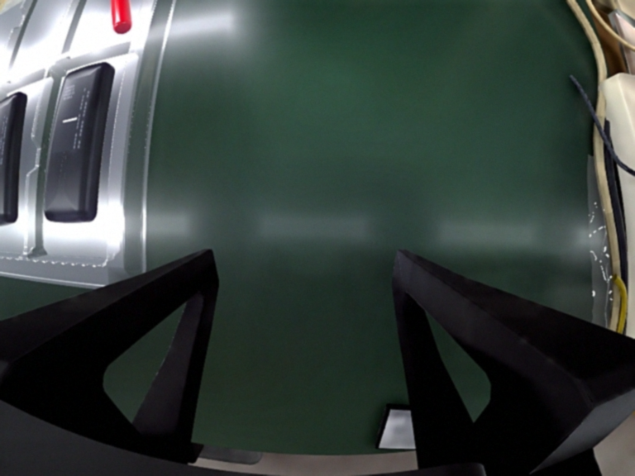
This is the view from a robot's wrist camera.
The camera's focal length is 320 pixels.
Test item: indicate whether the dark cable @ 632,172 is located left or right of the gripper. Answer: Right
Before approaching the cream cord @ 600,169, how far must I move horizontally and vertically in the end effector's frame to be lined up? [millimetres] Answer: Right by 207 mm, up by 19 mm
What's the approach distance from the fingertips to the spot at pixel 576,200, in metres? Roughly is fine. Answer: 0.08 m
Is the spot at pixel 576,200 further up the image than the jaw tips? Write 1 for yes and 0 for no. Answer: 1
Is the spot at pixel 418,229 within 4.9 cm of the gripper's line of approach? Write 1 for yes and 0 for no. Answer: 0
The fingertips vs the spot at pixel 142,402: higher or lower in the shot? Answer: Higher
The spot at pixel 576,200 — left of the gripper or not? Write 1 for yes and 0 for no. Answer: 0
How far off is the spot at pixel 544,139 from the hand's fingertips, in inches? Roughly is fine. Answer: 7 in
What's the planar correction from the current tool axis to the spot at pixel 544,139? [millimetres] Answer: Right by 156 mm, up by 30 mm
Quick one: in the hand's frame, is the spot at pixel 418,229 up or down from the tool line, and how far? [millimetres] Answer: Down by 24 mm
